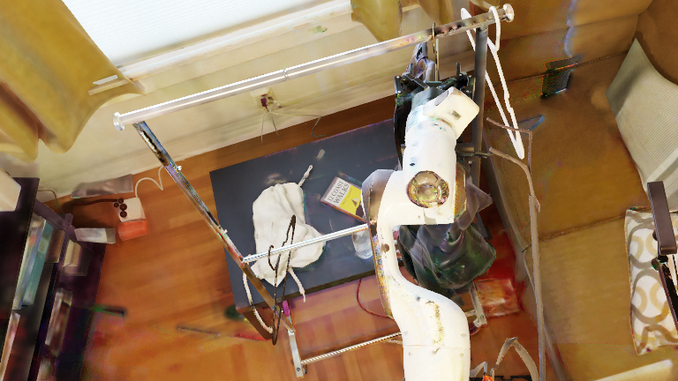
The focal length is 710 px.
(1) Give me the direct distance from the dark brown clothes hanger at (274, 337) to the white plastic hanger at (490, 43). Tell me briefly.
Solution: Estimated: 1.13 m.
(2) How far does the camera sit from the yellow book at (346, 203)? Tell me briefly.
Solution: 2.51 m.
(3) Assess if the dark brown clothes hanger at (274, 337) is at a larger distance from the camera than the white plastic hanger at (490, 43). Return a boolean.
Solution: True
(4) Find the distance between the metal clothes rack at (194, 101) and the camera. Tell me briefly.
Solution: Somewhere near 1.35 m.
(5) The spot at pixel (318, 268) or the spot at pixel (419, 278): which one is farther away from the camera? Tell me briefly.
Solution: The spot at pixel (318, 268) is further.
(6) At what distance from the camera does the spot at pixel (613, 81) appear? Tell me briefly.
Solution: Estimated at 2.54 m.
(7) How far does the camera sit from the spot at pixel (283, 203)? Tell me briefly.
Solution: It's about 2.52 m away.
(8) I'd like to know the distance between the yellow book at (346, 203) and the metal clothes rack at (194, 101). Tell me briefly.
Solution: approx 1.22 m
